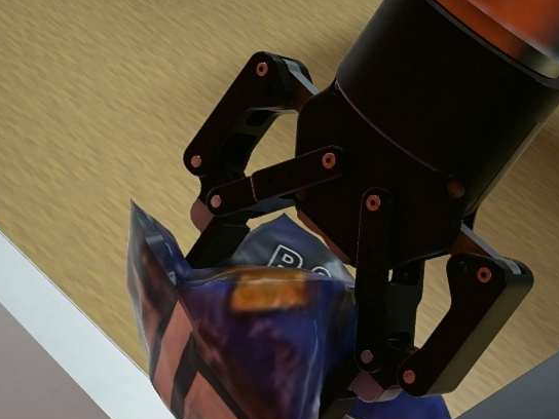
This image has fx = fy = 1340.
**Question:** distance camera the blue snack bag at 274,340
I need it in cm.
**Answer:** 48.1

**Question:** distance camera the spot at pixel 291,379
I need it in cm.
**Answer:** 47.6

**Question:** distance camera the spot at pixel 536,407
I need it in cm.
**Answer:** 136.1

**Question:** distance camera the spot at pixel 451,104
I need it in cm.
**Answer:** 46.5

